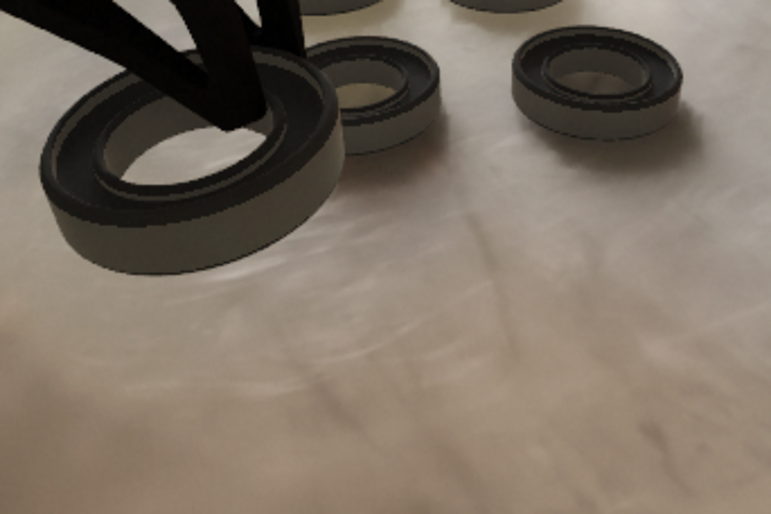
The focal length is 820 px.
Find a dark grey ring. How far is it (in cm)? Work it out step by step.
Pixel: (591, 43)
Edges: (512, 75), (680, 90)
Size in pixels = sqrt((680 - 512)**2 + (90 - 75)**2) = 169 px
True size ~ 7.0 cm
Distance = focal length * true size / size in pixels = 820 * 7.0 / 169 = 34.0 cm
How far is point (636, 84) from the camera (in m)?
0.357
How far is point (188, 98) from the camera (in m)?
0.187
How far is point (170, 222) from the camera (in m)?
0.155
